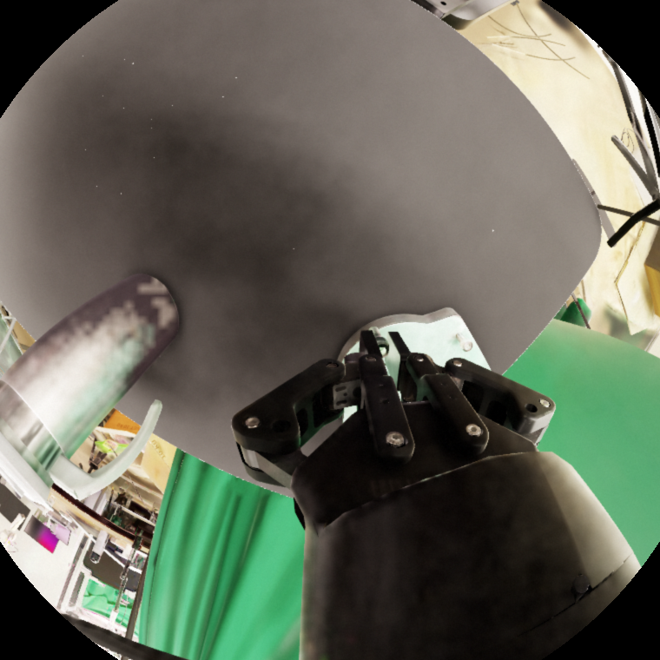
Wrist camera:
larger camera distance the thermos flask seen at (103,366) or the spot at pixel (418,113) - the spot at pixel (418,113)
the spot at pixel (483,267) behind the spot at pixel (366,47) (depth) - 10.1 centimetres
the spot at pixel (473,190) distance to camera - 21.2 centimetres
